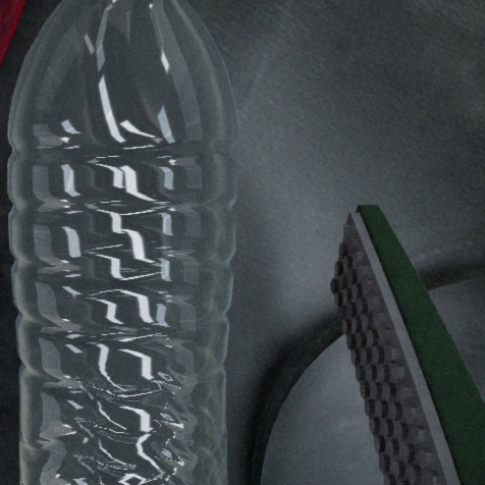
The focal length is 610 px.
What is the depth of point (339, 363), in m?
0.19
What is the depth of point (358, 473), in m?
0.19
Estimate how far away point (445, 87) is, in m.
0.19
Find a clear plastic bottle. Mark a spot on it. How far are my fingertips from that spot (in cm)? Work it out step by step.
Where the fingertips would meet: pixel (143, 217), depth ≈ 13.6 cm
Clear plastic bottle: pixel (149, 144), depth ≈ 13.5 cm
Forward = object depth − fingertip depth = 13.5 − 13.6 = -0.1 cm
Right of the fingertips ≈ 0.1 cm
Down from the fingertips ≈ -1.6 cm
Total distance = √(forward² + right² + down²) = √((-0.1)² + 0.1² + (-1.6)²) = 1.6 cm
